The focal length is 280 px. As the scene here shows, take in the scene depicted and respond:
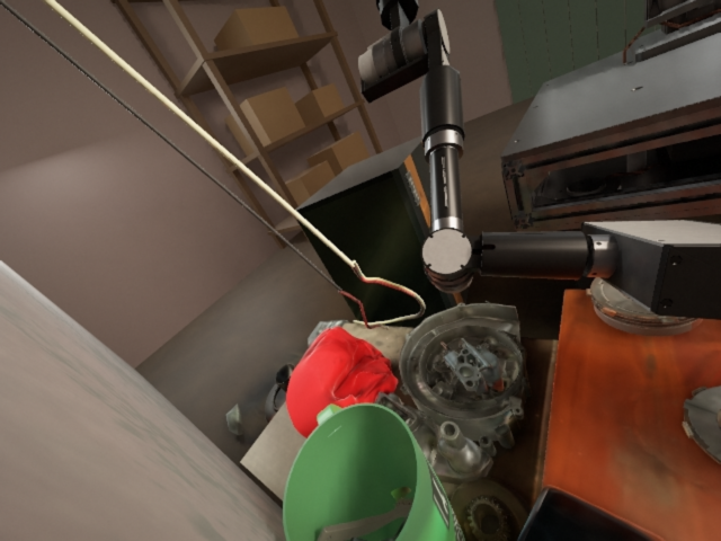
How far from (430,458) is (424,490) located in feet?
0.59

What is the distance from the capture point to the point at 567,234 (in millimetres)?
236

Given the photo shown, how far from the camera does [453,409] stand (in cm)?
39.0

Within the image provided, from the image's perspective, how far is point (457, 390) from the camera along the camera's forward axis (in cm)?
42.5

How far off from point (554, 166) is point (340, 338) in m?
0.43

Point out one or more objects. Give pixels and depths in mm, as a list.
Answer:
- grey round plate [685, 425]: 248 mm

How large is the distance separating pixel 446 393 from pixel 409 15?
59.2cm

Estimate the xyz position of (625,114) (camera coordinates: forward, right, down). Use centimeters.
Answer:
(35.2, 33.3, -19.6)

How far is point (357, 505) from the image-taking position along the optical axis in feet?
1.03

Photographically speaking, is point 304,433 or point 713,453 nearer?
point 713,453

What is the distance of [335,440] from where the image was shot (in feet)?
0.96

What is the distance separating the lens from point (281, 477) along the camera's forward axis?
46.6 centimetres

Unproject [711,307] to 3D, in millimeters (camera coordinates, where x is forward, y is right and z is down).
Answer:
(162, 203, 21)

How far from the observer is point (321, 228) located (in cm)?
62.4

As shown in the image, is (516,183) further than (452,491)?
Yes

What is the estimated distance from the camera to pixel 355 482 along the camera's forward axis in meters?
0.32

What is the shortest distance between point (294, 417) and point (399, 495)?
17.0 centimetres

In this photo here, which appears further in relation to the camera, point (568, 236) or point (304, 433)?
point (304, 433)
